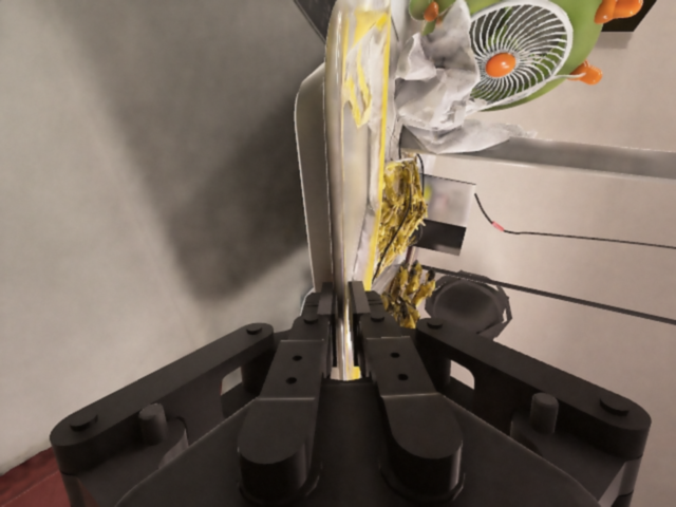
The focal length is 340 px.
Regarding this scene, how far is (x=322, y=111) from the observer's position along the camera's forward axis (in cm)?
11.9

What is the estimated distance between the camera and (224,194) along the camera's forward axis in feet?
0.672

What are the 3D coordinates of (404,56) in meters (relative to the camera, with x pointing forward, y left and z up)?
(0.436, -0.084, 0.251)

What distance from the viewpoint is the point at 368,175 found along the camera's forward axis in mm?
454

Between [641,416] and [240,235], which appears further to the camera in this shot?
[240,235]

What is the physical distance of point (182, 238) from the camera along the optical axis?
0.181 meters

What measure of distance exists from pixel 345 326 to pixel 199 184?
109mm

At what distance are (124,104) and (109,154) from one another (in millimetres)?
21

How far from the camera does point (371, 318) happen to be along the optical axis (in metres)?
0.115

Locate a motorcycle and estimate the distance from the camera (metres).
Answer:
(404,275), 0.734 metres

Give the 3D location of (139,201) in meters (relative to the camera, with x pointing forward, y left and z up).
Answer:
(0.153, 0.089, 0.023)

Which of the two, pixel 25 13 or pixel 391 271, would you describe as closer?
pixel 25 13

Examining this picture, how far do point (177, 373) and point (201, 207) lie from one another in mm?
119

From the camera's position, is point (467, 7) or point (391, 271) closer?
point (467, 7)

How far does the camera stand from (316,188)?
14.0 centimetres

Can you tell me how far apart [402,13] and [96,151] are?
47.2cm

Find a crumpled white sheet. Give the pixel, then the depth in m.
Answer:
(426, 95), 0.464 m

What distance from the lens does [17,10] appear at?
0.333ft

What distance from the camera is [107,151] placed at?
0.442 ft
